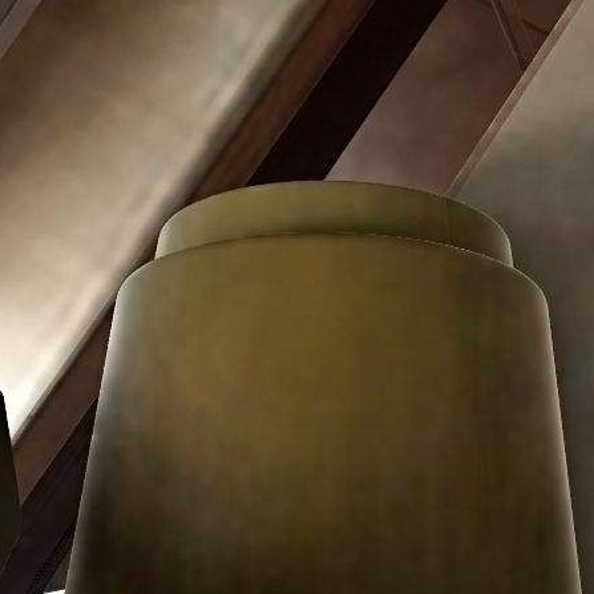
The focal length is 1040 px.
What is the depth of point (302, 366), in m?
0.111
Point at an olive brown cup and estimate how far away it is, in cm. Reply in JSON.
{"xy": [271, 564], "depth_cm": 10.3}
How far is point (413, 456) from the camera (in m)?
0.109
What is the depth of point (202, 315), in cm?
11.6
